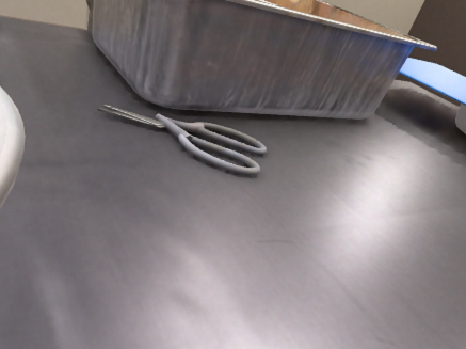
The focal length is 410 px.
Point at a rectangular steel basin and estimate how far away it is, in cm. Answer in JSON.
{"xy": [230, 45], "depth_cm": 49.6}
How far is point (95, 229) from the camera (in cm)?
30.0
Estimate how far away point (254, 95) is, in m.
0.567
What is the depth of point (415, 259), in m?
0.392
